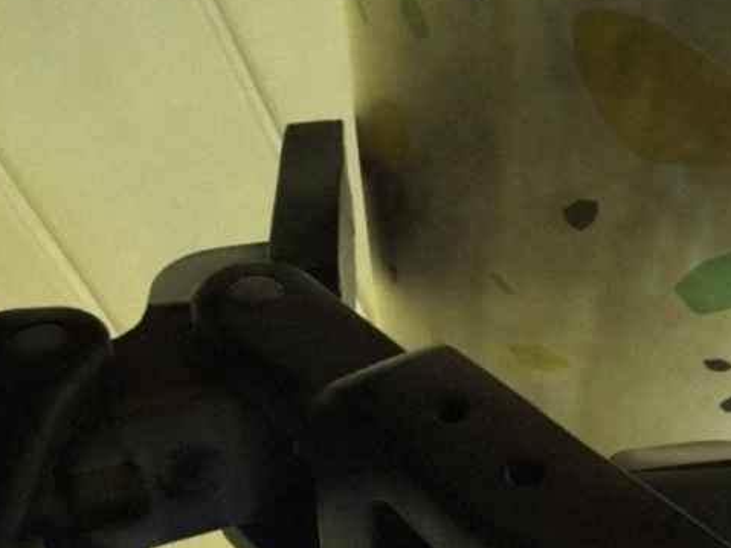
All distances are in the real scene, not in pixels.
point x=660, y=536 ↔ point x=690, y=78 distance - 1.5in
point x=298, y=496 distance from lens - 4.9in
depth reading for point x=341, y=238 - 5.3in
range to point x=660, y=536 - 3.2in
